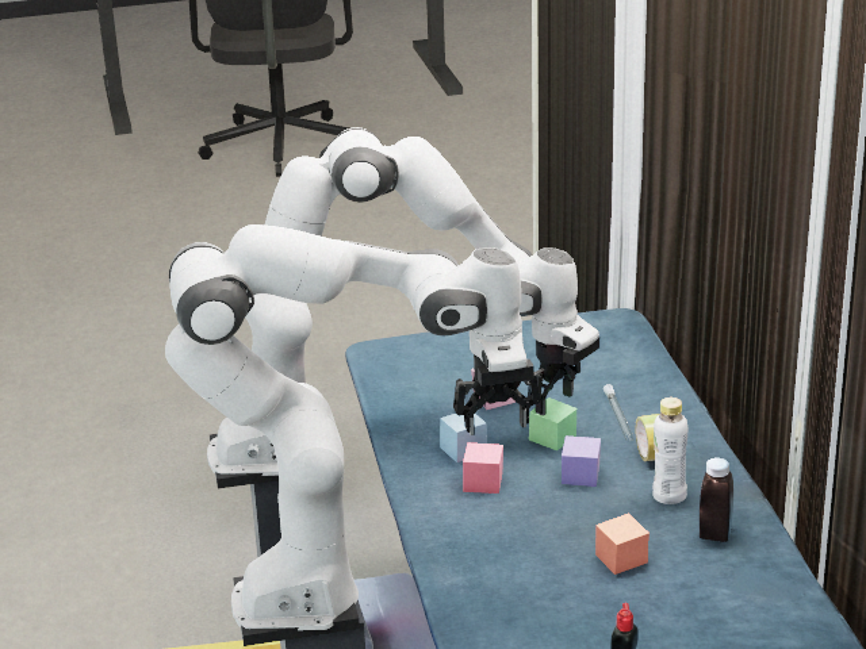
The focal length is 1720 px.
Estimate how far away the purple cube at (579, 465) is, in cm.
337.0
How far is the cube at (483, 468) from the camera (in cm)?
340.4
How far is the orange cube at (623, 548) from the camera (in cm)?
308.3
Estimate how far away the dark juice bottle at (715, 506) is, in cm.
303.5
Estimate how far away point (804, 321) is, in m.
3.661
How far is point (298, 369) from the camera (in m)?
3.351
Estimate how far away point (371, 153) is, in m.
3.141
